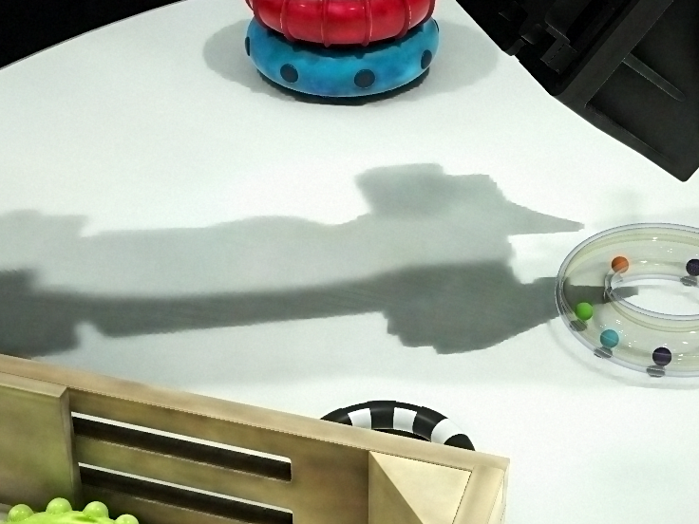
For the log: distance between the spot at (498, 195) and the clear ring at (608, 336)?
distance from the spot at (498, 195) to the clear ring at (608, 336) is roughly 12.8 cm
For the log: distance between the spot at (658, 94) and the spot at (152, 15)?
distance from the spot at (658, 94) to the spot at (152, 15) is roughly 36.6 cm
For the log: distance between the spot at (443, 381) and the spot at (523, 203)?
distance from the spot at (443, 381) to the spot at (523, 203) is roughly 12.9 cm
